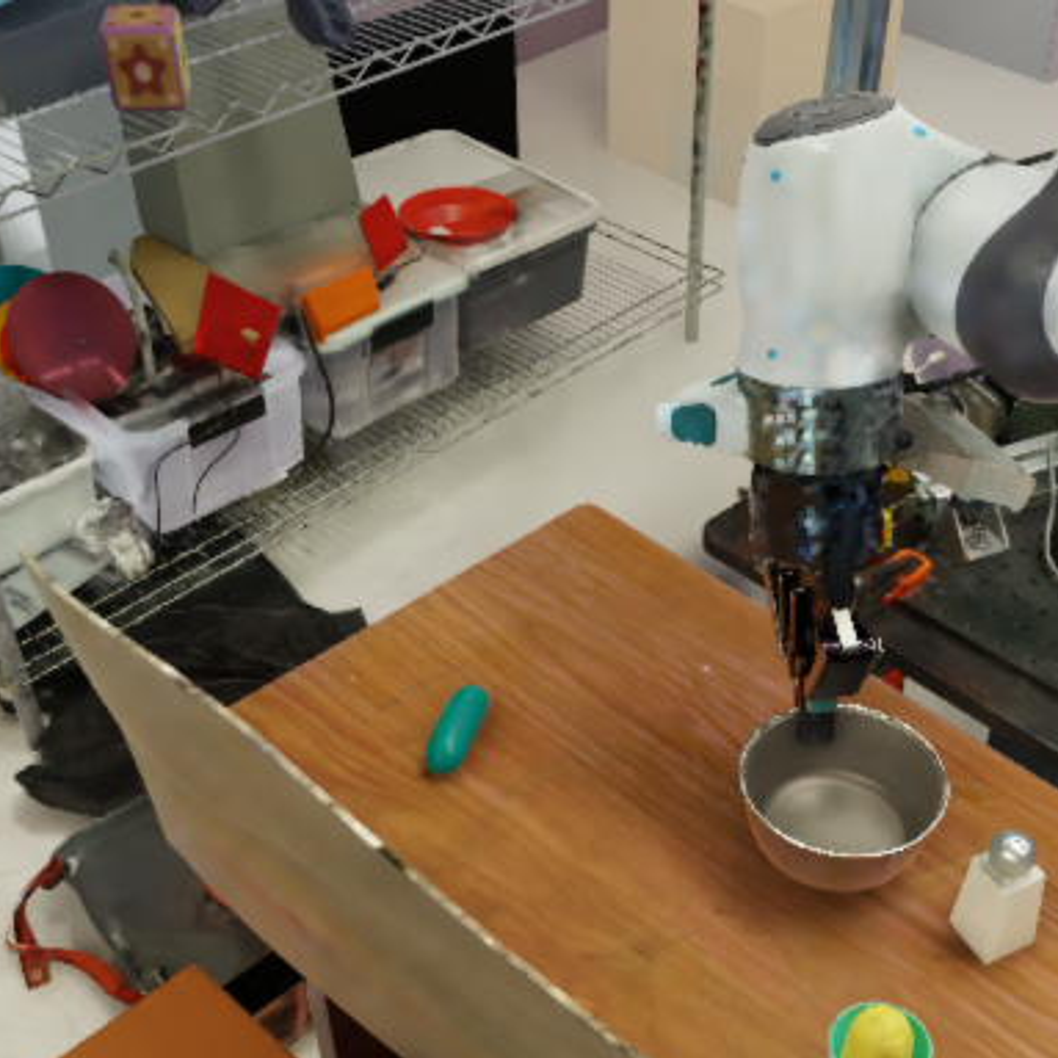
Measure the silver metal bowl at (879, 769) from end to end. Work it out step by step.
Physical span ~ 11.8 cm
Opposite edges: (769, 721), (909, 861)
Apparent span = sqrt((909 - 769)**2 + (861 - 721)**2) = 198 px
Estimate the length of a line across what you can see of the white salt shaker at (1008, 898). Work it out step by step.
Physical span ~ 4.2 cm
Opposite edges: (964, 882), (1038, 910)
Apparent span = sqrt((1038 - 964)**2 + (910 - 882)**2) = 79 px
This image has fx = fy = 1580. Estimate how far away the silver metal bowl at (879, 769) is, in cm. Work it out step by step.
Depth = focal length * physical span / apparent span = 1580 * 11.8 / 198 = 94.2 cm
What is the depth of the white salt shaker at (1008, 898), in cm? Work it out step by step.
Depth = focal length * physical span / apparent span = 1580 * 4.2 / 79 = 84.0 cm
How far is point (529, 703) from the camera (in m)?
1.013
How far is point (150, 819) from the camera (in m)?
1.814
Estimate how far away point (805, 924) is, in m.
0.890
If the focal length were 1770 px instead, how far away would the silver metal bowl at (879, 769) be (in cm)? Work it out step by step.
Depth = focal length * physical span / apparent span = 1770 * 11.8 / 198 = 105.5 cm
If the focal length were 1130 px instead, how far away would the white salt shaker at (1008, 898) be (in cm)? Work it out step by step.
Depth = focal length * physical span / apparent span = 1130 * 4.2 / 79 = 60.1 cm
